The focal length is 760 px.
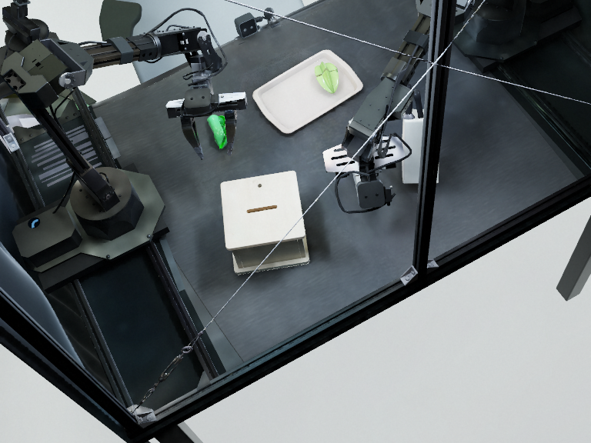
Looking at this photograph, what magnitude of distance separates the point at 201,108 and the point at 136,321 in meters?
0.442

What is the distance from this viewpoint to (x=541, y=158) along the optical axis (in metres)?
1.557

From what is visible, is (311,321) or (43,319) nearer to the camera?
(43,319)

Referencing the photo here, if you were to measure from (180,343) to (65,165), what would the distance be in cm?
51.7

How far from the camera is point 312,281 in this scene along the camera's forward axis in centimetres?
147.6

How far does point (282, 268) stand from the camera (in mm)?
1496

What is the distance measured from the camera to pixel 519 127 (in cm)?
160.0

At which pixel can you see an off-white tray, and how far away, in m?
[298,104], 1.686 m

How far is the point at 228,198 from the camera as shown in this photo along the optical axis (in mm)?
1458

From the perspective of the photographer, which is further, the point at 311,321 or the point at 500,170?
the point at 500,170

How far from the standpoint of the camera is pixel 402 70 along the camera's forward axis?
4.316 ft

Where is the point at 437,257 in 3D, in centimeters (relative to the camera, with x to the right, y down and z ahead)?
(27.3, 6.9, 145.3)

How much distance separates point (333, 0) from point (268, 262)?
0.722 meters

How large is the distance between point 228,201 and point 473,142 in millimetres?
540

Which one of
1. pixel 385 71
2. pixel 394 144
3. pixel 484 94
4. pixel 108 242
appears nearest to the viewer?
pixel 385 71

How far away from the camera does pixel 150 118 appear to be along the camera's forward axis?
5.630 feet

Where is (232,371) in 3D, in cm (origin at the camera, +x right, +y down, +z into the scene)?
(-11.6, 27.5, 138.4)

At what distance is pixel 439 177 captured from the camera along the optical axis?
156.1cm
